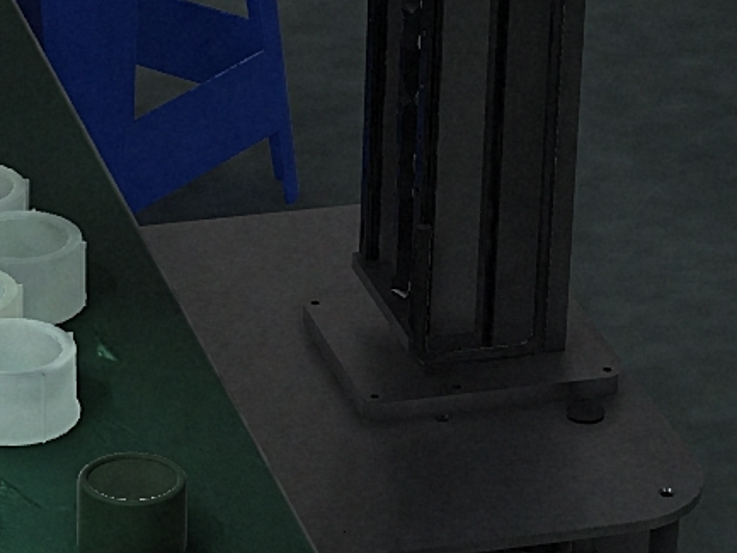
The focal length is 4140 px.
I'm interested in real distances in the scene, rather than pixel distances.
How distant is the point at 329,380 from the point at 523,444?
160mm

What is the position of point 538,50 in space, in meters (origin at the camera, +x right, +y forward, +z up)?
(0.117, 2.839, 0.155)

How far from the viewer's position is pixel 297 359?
2.960 m

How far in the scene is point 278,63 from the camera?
3957 millimetres

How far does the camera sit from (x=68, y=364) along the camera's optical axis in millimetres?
1999

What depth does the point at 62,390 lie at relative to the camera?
6.561 ft

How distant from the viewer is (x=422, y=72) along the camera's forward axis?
2.796m

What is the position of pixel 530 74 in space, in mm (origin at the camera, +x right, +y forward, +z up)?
(111, 2845, 139)

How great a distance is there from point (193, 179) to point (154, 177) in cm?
6.4

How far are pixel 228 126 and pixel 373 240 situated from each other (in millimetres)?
947

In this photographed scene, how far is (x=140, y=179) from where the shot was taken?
379.9 centimetres

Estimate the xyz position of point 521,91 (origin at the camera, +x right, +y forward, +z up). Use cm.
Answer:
(10.6, 284.9, 12.8)

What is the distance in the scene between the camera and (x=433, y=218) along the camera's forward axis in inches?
111.83

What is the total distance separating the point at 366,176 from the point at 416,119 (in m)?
0.095

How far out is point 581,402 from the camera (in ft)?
9.545

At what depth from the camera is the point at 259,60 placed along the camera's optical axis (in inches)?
154.62
